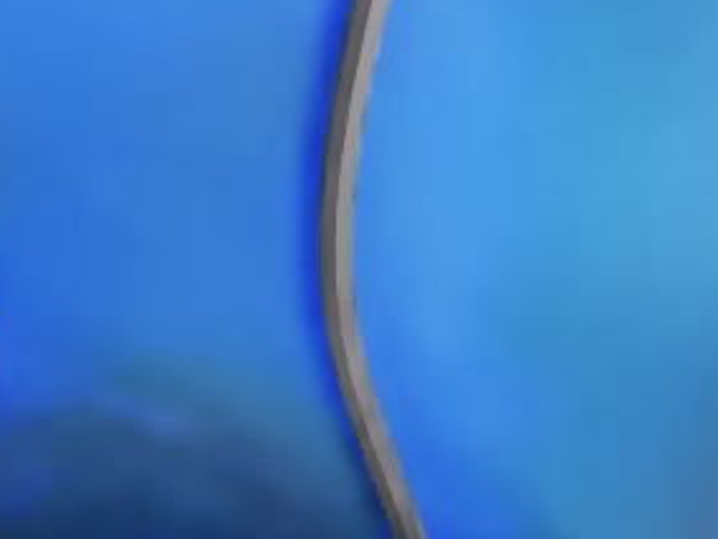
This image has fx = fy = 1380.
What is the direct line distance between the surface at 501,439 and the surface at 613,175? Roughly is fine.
2 centimetres
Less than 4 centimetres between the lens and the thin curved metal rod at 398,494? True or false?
false
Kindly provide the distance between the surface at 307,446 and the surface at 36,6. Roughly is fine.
3 centimetres
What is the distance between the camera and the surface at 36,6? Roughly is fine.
8 centimetres
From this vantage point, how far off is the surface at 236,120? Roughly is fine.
9 centimetres
